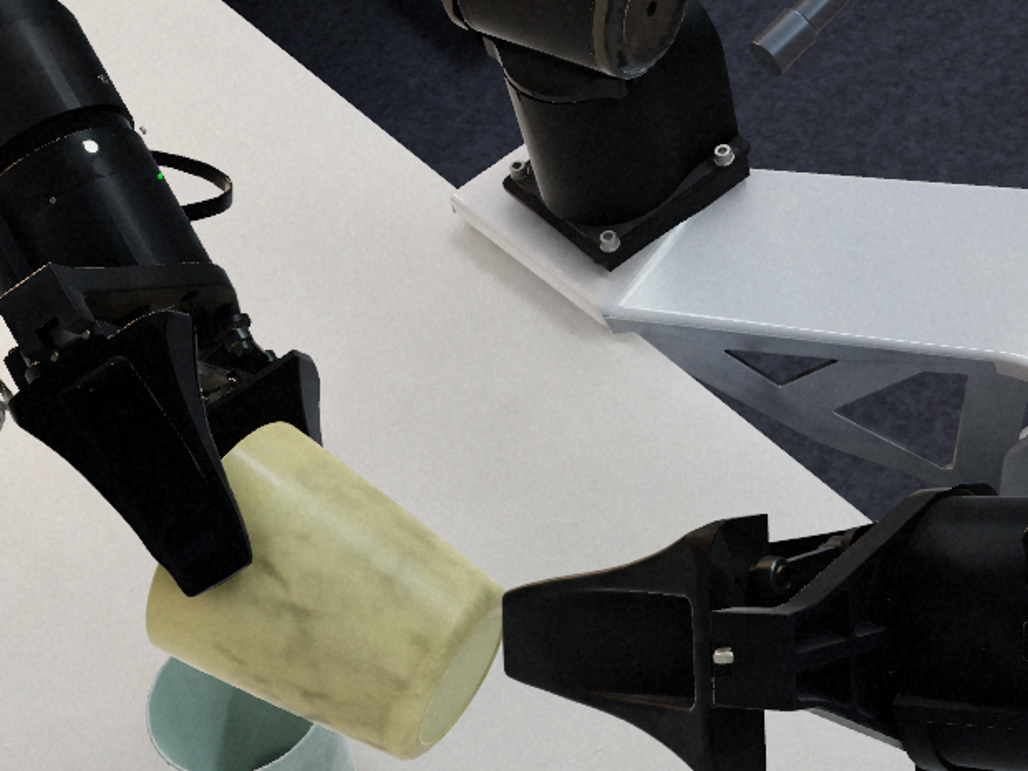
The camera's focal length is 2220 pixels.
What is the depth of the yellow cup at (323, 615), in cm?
62.3
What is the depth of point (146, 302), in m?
0.627
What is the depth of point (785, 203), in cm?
106.1
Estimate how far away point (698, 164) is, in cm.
104.5
